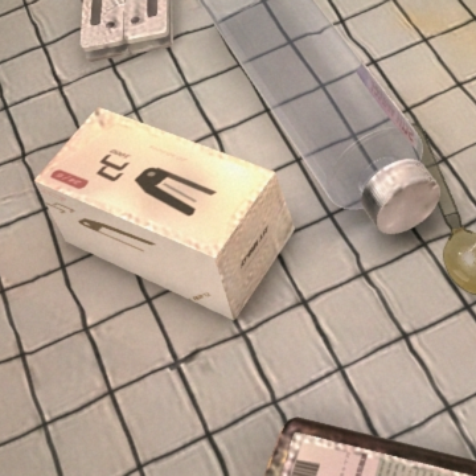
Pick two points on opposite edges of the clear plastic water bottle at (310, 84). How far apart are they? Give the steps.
True size ≈ 6.1 cm
Edge pixels: (271, 110), (356, 54)
Apparent size = √((356 - 271)² + (110 - 54)²) = 102 px
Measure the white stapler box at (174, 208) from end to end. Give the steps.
True size ≈ 13.7 cm
Edge pixels: (57, 153), (276, 256)
Apparent size = √((276 - 57)² + (256 - 153)²) = 242 px
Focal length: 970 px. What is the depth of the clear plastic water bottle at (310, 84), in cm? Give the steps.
Distance = focal length × true size / apparent size = 970 × 6.1 / 102 = 58.0 cm
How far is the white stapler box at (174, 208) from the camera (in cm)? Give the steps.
Distance = focal length × true size / apparent size = 970 × 13.7 / 242 = 54.9 cm
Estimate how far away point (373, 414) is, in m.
0.502
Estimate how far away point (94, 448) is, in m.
0.509
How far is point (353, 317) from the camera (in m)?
0.535
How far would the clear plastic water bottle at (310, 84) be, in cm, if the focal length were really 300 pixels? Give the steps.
Distance = focal length × true size / apparent size = 300 × 6.1 / 102 = 17.9 cm
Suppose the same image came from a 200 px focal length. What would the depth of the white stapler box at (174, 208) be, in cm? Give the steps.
Distance = focal length × true size / apparent size = 200 × 13.7 / 242 = 11.3 cm
